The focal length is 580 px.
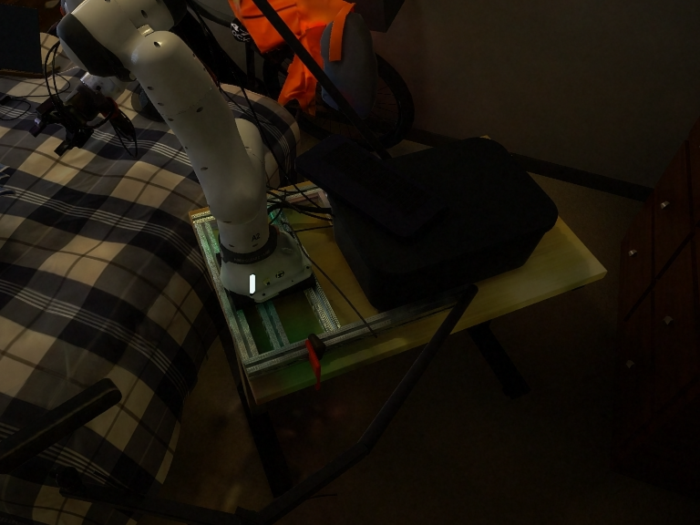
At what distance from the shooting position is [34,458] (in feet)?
4.169

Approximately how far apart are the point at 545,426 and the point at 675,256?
2.362 feet

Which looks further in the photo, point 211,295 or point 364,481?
point 364,481

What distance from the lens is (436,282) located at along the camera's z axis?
4.524 ft

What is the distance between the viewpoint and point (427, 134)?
9.563ft

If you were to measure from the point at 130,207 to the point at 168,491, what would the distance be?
0.891m

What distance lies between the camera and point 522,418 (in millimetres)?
2033

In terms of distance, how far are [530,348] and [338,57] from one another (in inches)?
50.92

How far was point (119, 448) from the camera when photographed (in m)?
1.420

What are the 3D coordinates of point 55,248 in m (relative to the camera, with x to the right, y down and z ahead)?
(-0.793, -0.038, 1.551)

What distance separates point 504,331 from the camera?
7.428 feet

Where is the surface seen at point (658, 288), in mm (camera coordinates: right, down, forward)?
(1037, 87, 1937)

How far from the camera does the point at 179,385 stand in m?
1.593

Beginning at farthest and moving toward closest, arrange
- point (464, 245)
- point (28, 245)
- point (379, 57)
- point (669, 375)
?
point (379, 57) > point (669, 375) > point (28, 245) > point (464, 245)

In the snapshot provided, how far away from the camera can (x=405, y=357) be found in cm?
216.2

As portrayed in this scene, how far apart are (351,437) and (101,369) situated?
0.890 meters

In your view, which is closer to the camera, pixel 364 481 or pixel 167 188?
pixel 167 188
